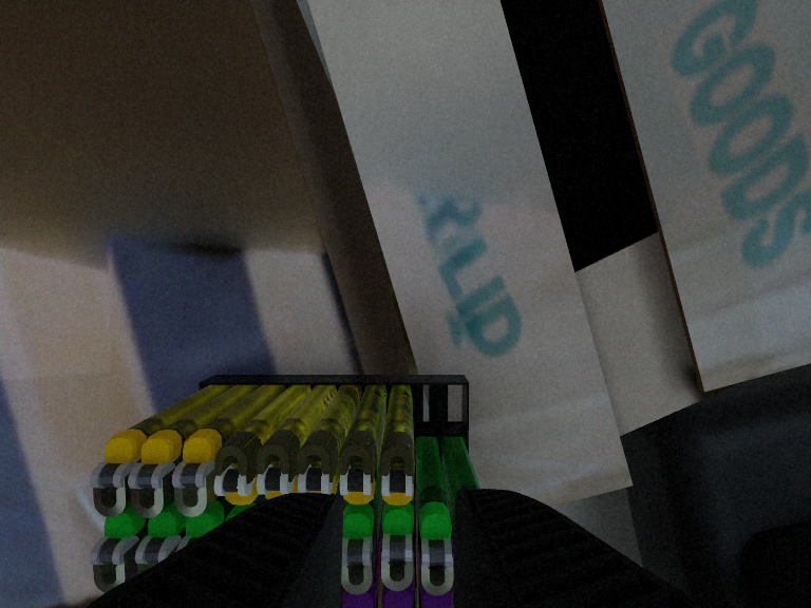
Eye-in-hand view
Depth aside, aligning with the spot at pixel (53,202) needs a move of 171 mm to the left and 101 mm up.
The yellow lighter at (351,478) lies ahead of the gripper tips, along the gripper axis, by 32 mm.
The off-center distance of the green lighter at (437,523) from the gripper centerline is 11 mm to the right.
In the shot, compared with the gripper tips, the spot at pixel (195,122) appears higher.
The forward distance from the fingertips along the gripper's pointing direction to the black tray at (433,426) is 104 mm.
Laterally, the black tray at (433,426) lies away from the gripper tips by 15 mm to the right.
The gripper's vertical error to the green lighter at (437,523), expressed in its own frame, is 17 mm down.
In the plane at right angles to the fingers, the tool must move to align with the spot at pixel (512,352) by 60 mm to the right and 25 mm up.
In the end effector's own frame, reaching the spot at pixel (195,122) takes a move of 99 mm to the left, 138 mm up and 103 mm forward.
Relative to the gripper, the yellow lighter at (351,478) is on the left.
